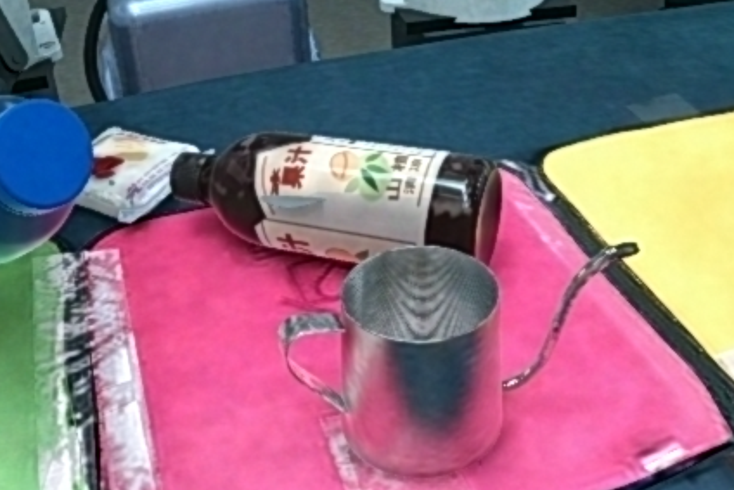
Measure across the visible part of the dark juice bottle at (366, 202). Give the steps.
Real size ~ 17.3 cm
Edge pixels: (199, 182), (500, 218)
Size in pixels = sqrt((500 - 199)**2 + (218 - 182)**2) = 303 px
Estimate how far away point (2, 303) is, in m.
0.51
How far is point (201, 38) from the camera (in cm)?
91.6
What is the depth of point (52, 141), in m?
0.31
